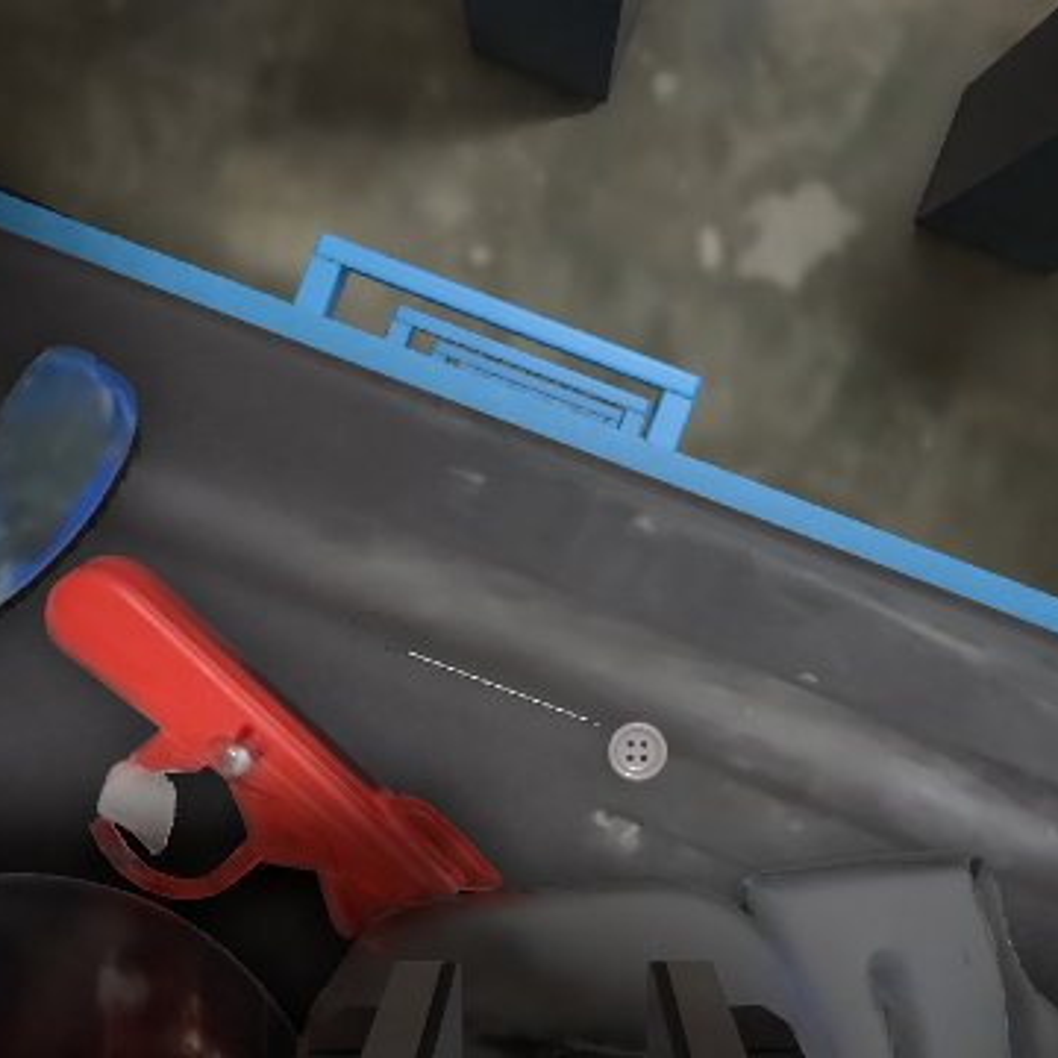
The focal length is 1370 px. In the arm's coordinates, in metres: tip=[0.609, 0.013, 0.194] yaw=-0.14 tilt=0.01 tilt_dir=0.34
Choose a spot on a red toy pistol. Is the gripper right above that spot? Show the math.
Red toy pistol: pixel (127, 648)
Where the gripper would land: (552, 788)
Gap right in the picture ≈ -0.076 m
Gap up in the picture ≈ 0.030 m
Picture right, in the arm's axes = (cos(yaw), sin(yaw)) = (cos(-0.14), sin(-0.14)) = (0.990, -0.140)
Picture up, in the arm's axes = (-sin(yaw), cos(yaw)) = (0.140, 0.990)
Move = gap right × picture right + gap up × picture up = -0.076 × (0.990, -0.140) + 0.030 × (0.140, 0.990) = (-0.071, 0.040) m
Goal = tip + move = (0.609, 0.013) + (-0.071, 0.040) = (0.538, 0.053) m
Distance to move = √((-0.071)² + 0.040²) = 0.081 m
Lined up (within 0.02 m)? 0.081 ≥ 0.02, so no
